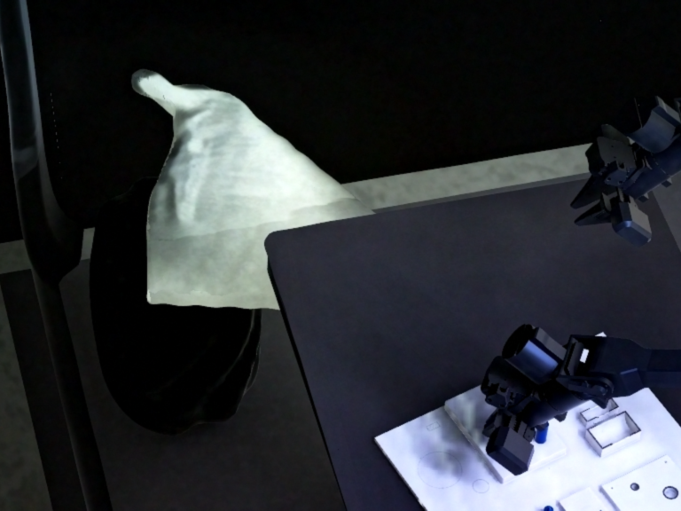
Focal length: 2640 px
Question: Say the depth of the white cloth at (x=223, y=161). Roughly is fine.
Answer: Approx. 4.2 m.

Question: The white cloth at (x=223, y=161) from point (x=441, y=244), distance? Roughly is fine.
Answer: Approx. 0.5 m.

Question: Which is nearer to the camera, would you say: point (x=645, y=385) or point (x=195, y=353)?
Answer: Point (x=645, y=385).

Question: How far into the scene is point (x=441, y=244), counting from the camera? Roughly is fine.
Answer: Approx. 3.9 m.

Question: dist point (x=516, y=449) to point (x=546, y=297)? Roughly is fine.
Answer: Approx. 0.4 m.

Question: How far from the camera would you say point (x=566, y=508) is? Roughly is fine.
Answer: Approx. 3.6 m.

